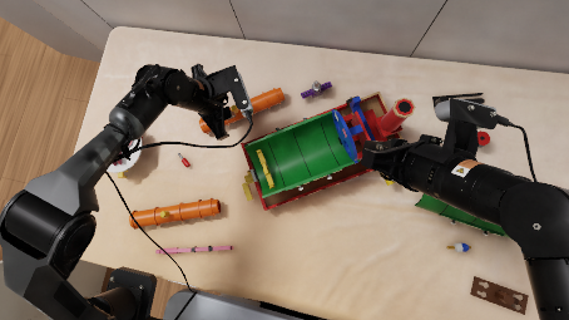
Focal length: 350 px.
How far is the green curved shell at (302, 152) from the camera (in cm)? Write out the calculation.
True size ~ 19.6 cm
Endpoints: (253, 171), (340, 139)
Size in the image = sqrt((340 - 253)**2 + (171 - 139)**2) = 93 px
Distance = focal length * true size / size in the image = 350 * 19.6 / 93 = 73.8 cm
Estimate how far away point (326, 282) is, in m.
0.72
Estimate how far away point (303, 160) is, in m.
0.73
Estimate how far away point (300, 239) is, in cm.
75.1
